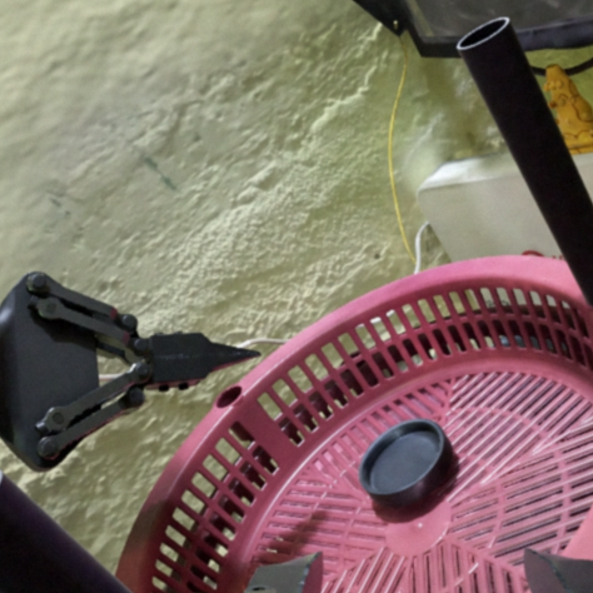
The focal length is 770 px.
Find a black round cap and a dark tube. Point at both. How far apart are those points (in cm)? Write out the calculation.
Black round cap: pixel (412, 469), depth: about 43.5 cm
Dark tube: pixel (26, 574), depth: about 21.6 cm
Difference in the image plane: about 11.9 cm
Depth difference = 43.5 - 21.6 = 21.9 cm
Distance = sqrt(difference in the image plane^2 + depth difference^2) = sqrt(11.9^2 + 21.9^2) = 24.9 cm
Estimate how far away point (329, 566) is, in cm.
42.7
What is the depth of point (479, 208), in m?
0.614
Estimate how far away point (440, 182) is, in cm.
62.3
